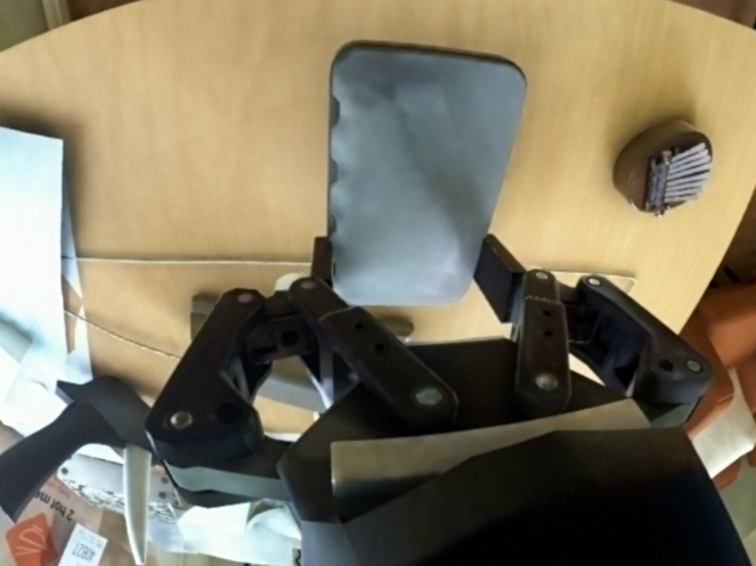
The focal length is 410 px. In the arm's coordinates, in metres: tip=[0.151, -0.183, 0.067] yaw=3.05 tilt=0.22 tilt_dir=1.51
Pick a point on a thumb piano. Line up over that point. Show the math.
Thumb piano: pixel (660, 152)
Where the gripper would land: (390, 200)
Error right in the picture ≈ 0.142 m
Error up in the picture ≈ 0.044 m
Picture right, in the arm's axes = (cos(yaw), sin(yaw)) = (cos(3.05), sin(3.05)) = (-0.996, 0.091)
Picture up, in the arm's axes = (-sin(yaw), cos(yaw)) = (-0.091, -0.996)
Move = error right × picture right + error up × picture up = 0.142 × (-0.996, 0.091) + 0.044 × (-0.091, -0.996) = (-0.145, -0.031) m
New position = tip + move = (0.151, -0.183) + (-0.145, -0.031) = (0.006, -0.214) m
Distance to move = √((-0.145)² + (-0.031)²) = 0.148 m
Lined up before moving (within 0.02 m)? 0.148 ≥ 0.02, so no
